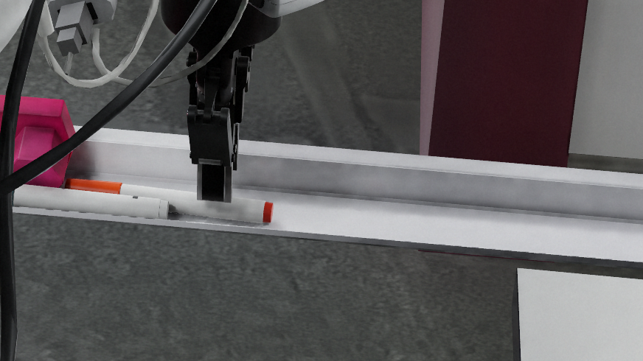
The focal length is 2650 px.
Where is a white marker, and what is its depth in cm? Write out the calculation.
Position in the image: (93, 198)
Endpoints: (13, 194), (168, 208)
Apparent size = √((168 − 13)² + (208 − 194)²) = 156 px
Real size ≈ 10.0 cm
Depth = focal length × real size ÷ apparent size = 2650 × 10.0 ÷ 156 = 169.9 cm
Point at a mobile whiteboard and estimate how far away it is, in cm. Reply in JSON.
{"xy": [562, 233], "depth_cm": 172.4}
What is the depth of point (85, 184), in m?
1.718
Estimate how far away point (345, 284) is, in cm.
315.8
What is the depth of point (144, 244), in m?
3.227
